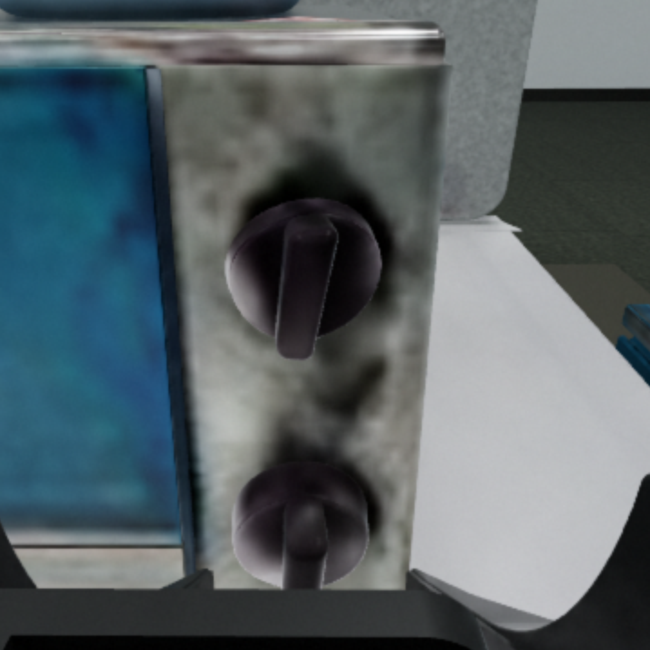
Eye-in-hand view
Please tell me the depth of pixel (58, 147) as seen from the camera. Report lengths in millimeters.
117 millimeters
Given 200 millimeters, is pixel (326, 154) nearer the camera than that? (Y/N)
Y
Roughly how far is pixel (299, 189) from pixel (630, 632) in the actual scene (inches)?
3.8 inches
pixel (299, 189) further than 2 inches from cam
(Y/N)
Y
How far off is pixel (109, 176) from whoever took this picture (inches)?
4.8 inches
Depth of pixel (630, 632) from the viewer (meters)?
0.057 meters
